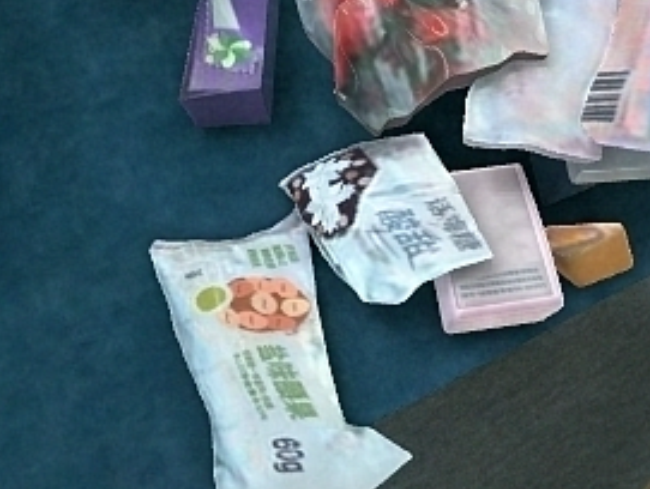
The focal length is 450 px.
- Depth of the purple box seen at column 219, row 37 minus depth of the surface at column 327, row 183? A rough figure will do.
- How much farther the purple box seen at column 219, row 37 is than the surface at column 327, row 183 from the camera: 6 cm.
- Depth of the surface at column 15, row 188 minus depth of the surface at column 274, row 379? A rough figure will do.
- How much farther the surface at column 15, row 188 is than the surface at column 274, row 379 from the camera: 10 cm.
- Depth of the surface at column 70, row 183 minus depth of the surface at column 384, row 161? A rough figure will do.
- How much farther the surface at column 70, row 183 is than the surface at column 384, row 161 from the camera: 7 cm.
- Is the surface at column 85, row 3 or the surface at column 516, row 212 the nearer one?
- Checking the surface at column 85, row 3 against the surface at column 516, row 212, the one with less depth is the surface at column 516, row 212.
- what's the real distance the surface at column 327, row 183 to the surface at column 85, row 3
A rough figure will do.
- The 3D distance between the surface at column 327, row 183 and the surface at column 85, row 3 comes to 29 cm.
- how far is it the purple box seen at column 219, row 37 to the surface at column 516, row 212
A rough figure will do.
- Measured point to point, the purple box seen at column 219, row 37 and the surface at column 516, row 212 are 25 cm apart.
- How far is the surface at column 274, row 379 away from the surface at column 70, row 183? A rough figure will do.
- Measured in 3D, the distance from the surface at column 274, row 379 to the surface at column 70, row 183 is 23 cm.
